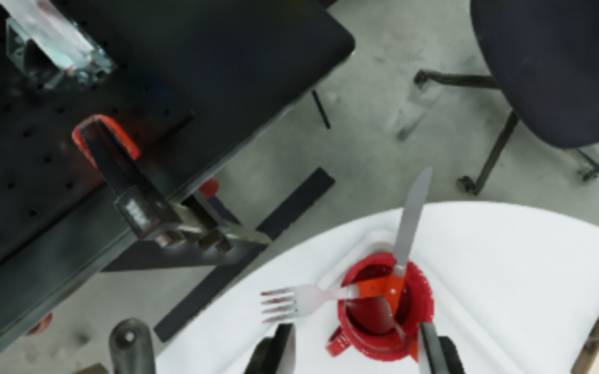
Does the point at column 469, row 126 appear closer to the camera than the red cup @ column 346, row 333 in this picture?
No.
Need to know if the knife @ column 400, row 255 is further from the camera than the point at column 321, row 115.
No.
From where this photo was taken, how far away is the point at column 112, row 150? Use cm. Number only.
26.5
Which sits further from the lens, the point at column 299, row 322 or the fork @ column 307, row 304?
point at column 299, row 322
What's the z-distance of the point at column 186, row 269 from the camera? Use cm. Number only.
120.5
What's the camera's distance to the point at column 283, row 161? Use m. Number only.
1.230
